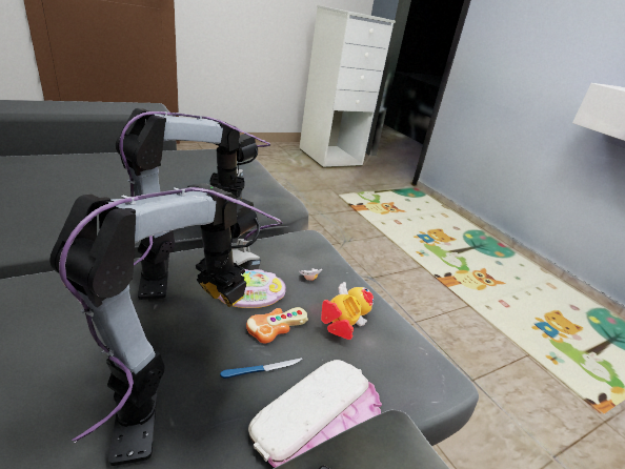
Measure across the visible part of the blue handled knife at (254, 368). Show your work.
True size ~ 19.0 cm
Edges: (220, 375), (300, 360)
Size in pixels = sqrt((300 - 220)**2 + (375 - 360)**2) = 81 px
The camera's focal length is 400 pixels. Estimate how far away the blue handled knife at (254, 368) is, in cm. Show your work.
Distance = focal length * true size / size in pixels = 400 * 19.0 / 81 = 93.8 cm
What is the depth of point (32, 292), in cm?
103.8
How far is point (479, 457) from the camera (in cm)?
131.7
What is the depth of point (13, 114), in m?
1.65
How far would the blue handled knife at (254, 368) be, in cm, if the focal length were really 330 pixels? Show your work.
Distance = focal length * true size / size in pixels = 330 * 19.0 / 81 = 77.4 cm
